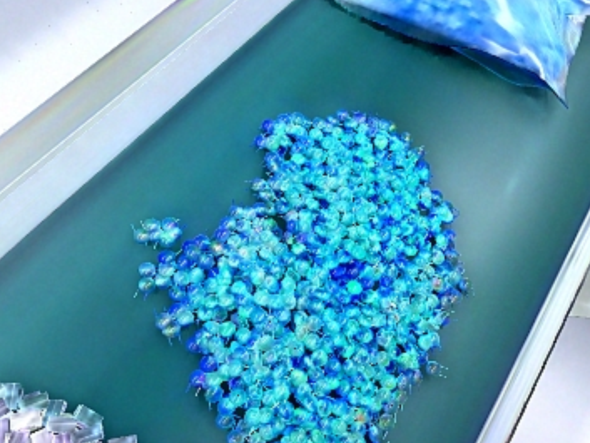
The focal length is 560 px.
(1) Between the point at (570,72) and the point at (77,218), which is nearer the lens?
Solution: the point at (77,218)
(2) please estimate depth for the point at (228,102)
No need to be exact. Say it as you would aloud.
Solution: twenty-nine centimetres
(3) What distance separates the point at (178,127) from the point at (570,72)? No need to be exact. Say it as you would aloud.
Solution: twenty-four centimetres
(4) Report the depth value at the point at (178,159). No need to be exact. Say it as you would aloud.
Solution: twenty-seven centimetres
(5) What is the depth value of the point at (178,127)? No need to be exact. Say it as you would aloud.
Solution: twenty-seven centimetres
(6) Compute the depth of the point at (385,62) in camera coordinates. No need to be exact. Say it as you would aloud.
Solution: thirty-two centimetres
